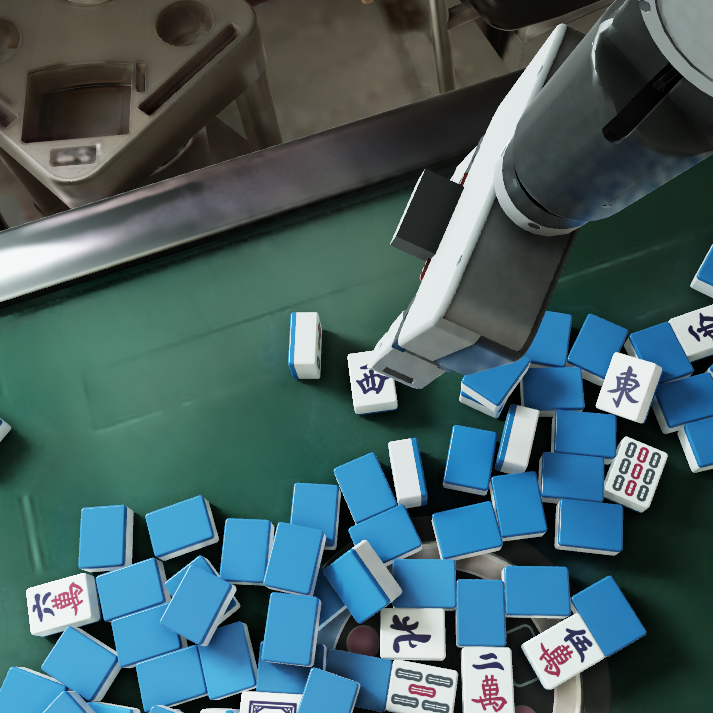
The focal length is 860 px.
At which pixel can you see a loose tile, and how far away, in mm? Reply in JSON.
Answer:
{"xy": [464, 462], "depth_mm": 649}

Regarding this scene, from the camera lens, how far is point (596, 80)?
0.784 feet

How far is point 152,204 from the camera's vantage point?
76.4 centimetres

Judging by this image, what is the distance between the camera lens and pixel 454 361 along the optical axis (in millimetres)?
420

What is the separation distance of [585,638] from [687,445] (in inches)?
6.56

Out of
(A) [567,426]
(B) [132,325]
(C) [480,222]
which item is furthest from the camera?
(B) [132,325]

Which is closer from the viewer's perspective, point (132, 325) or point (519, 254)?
point (519, 254)

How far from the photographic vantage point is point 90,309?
740mm

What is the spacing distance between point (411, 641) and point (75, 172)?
31.47 inches

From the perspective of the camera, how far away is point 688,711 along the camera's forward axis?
59.8cm

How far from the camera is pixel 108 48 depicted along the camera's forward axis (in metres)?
1.21

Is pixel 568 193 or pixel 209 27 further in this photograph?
pixel 209 27

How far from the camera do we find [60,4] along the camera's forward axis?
4.066 ft

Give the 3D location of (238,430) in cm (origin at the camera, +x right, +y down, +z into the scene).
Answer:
(-9.5, 5.9, 69.3)

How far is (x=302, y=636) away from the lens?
590 millimetres

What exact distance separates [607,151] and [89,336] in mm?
566

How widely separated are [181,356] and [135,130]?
1.797 ft

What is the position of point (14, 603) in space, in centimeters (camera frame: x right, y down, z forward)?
(-25.9, 18.7, 65.4)
